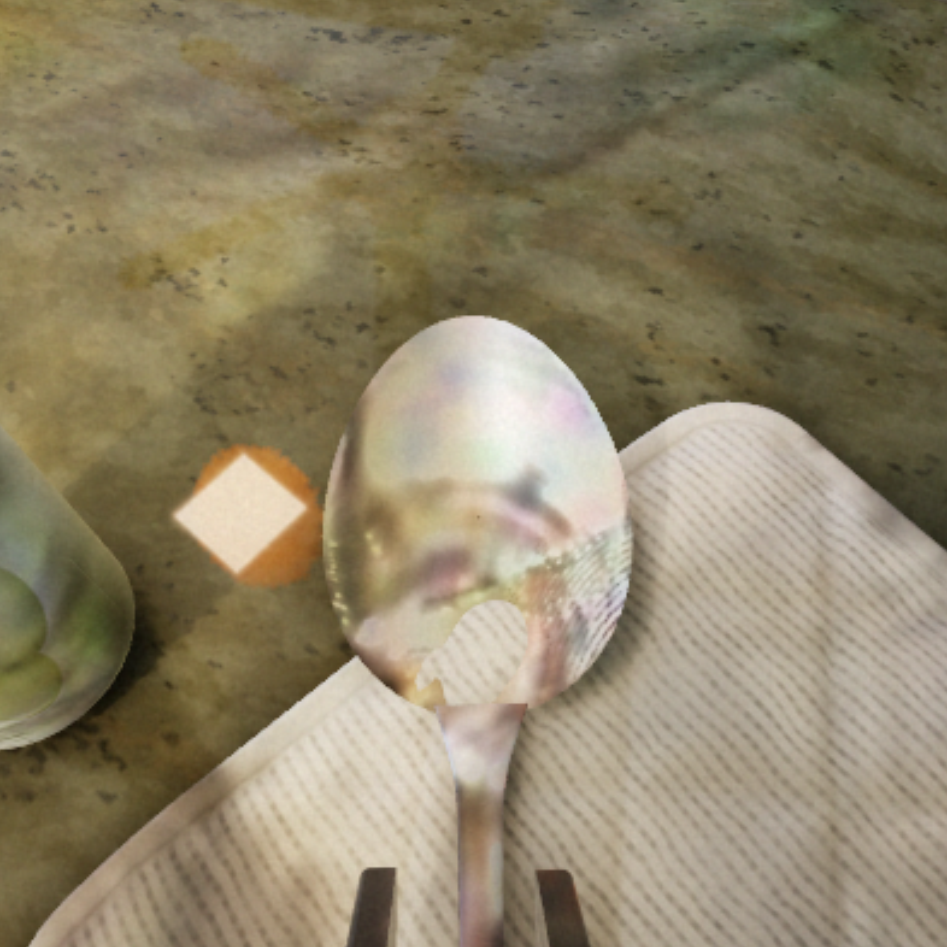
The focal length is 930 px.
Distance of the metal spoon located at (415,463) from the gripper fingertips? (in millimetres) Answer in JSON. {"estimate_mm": 98}
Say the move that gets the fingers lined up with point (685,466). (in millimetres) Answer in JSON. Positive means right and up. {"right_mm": 54, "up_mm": 73}
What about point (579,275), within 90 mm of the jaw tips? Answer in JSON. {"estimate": false}
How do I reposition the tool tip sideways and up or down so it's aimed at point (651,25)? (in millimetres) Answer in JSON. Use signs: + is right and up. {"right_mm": 66, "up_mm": 216}
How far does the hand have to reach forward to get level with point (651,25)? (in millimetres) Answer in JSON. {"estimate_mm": 179}
